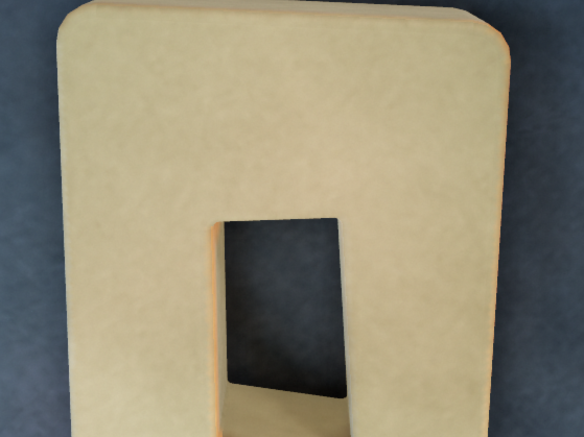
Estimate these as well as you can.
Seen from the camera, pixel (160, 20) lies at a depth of nineteen centimetres.
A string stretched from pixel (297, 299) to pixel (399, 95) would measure five centimetres.
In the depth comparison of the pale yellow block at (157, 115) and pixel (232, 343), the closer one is the pale yellow block at (157, 115).
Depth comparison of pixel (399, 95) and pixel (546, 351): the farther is pixel (546, 351).
